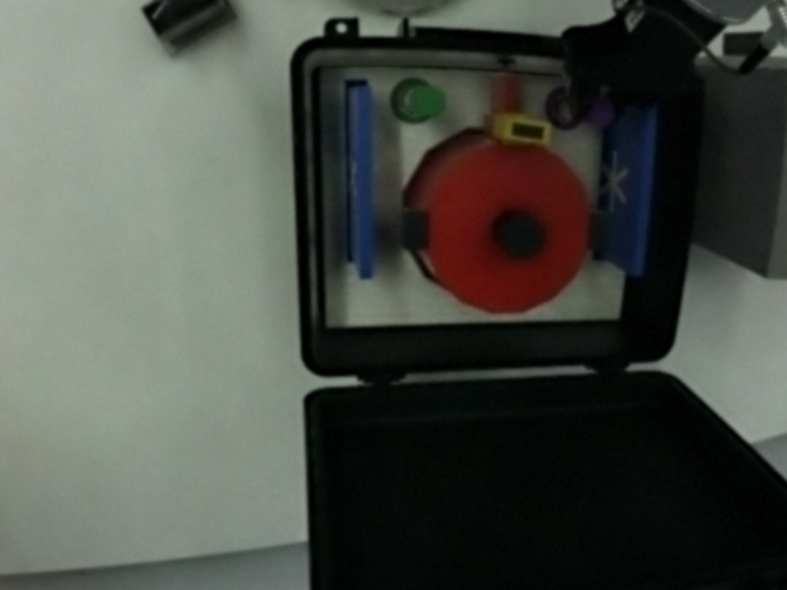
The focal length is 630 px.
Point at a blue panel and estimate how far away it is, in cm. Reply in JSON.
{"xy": [363, 105], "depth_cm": 34.7}
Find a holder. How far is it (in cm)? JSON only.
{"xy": [189, 28], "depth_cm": 39.9}
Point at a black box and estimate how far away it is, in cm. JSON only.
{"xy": [421, 504], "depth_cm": 34.6}
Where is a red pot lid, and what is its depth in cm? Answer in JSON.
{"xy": [511, 248], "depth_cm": 36.8}
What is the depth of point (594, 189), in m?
0.431
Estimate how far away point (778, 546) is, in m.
0.285
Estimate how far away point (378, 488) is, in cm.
36.1
